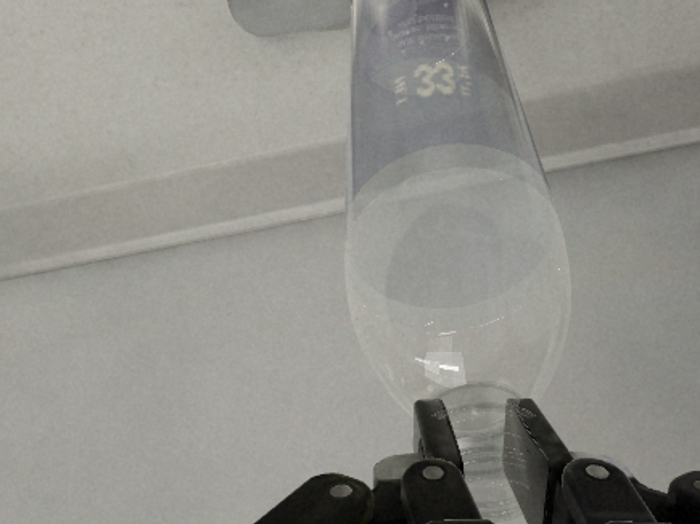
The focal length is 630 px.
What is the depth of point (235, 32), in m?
0.54
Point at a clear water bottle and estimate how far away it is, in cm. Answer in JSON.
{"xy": [417, 156], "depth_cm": 19.1}
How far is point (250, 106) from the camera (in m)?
0.59
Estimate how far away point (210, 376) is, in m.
0.45
